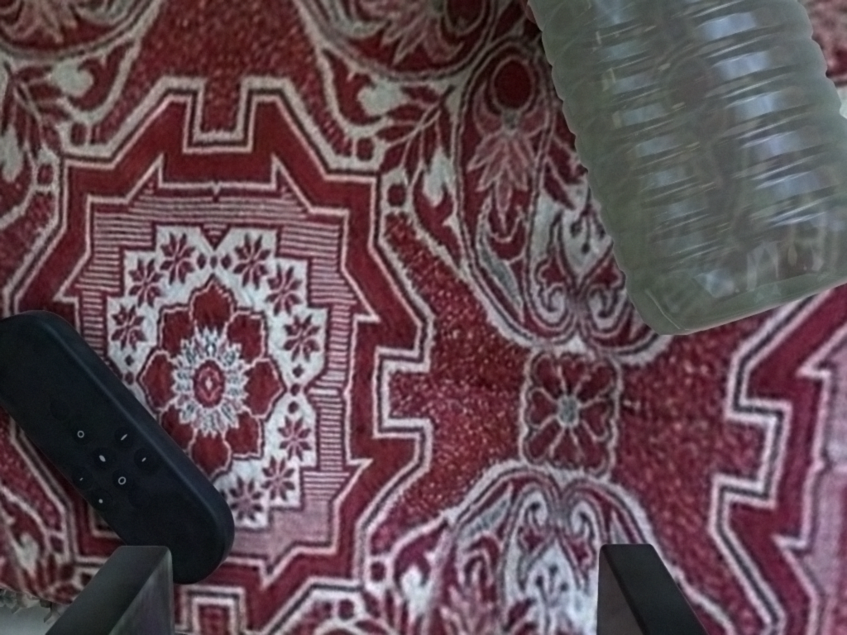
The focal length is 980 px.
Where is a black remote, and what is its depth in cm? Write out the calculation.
Position in the image: (62, 420)
Edge pixels: (67, 480), (147, 410)
Size in pixels = sqrt((147 - 67)^2 + (480 - 410)^2) = 106 px
Actual size ≈ 3.7 cm
Distance from the camera = focal length * actual size / size in pixels = 980 * 3.7 / 106 = 34.2 cm
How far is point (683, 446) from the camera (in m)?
0.298
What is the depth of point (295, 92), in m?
0.328
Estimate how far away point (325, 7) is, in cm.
32.7
